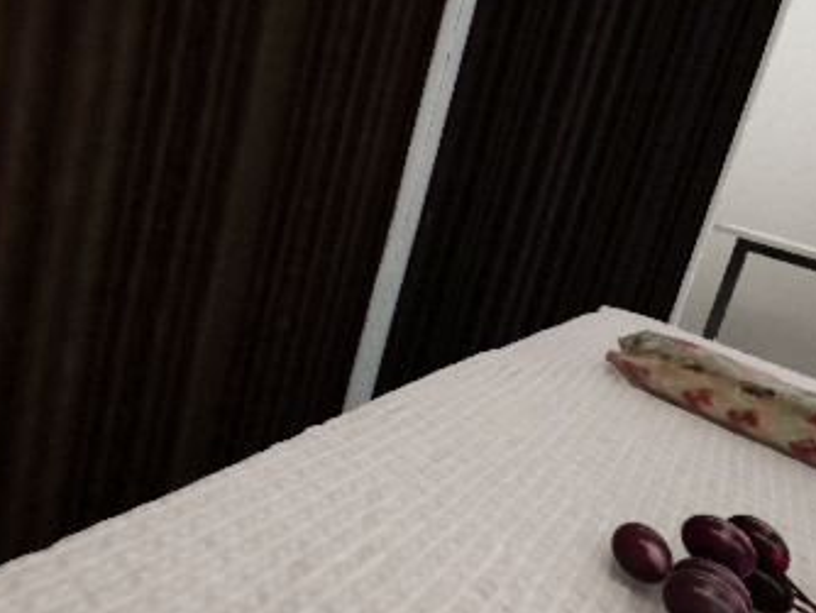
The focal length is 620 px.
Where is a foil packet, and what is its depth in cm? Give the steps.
Pixel: (709, 379)
Edge pixels: (739, 434), (767, 371)
Span in the image = √((767 − 739)² + (434 − 371)²) = 69 px
Real span ≈ 4.6 cm
Depth = focal length × real span ÷ span in the image = 620 × 4.6 ÷ 69 = 41.3 cm
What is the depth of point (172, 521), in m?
0.186
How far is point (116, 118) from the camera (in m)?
0.353
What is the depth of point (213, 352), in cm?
49.7
